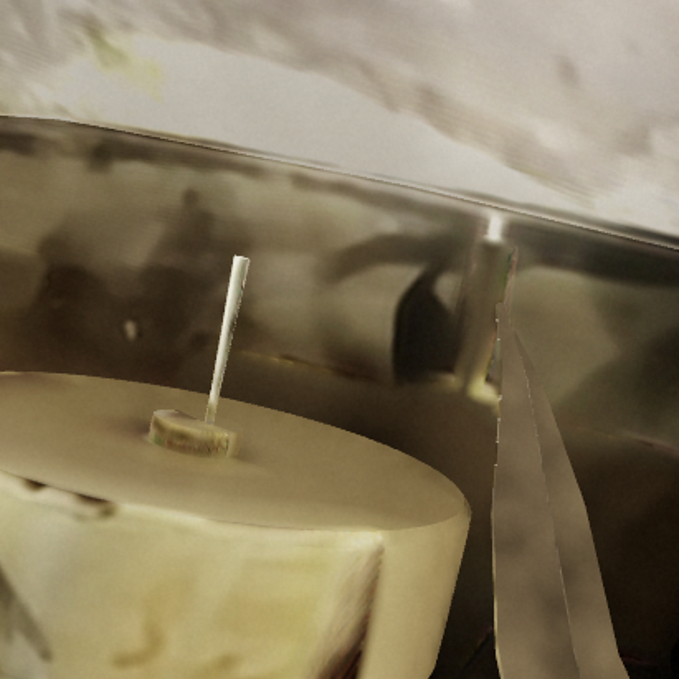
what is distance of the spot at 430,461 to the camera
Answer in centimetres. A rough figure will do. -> 29 centimetres
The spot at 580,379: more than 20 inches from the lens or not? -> no
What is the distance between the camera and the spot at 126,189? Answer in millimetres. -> 315 millimetres
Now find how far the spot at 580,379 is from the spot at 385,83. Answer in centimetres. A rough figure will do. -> 8 centimetres
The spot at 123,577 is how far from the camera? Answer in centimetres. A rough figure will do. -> 18 centimetres
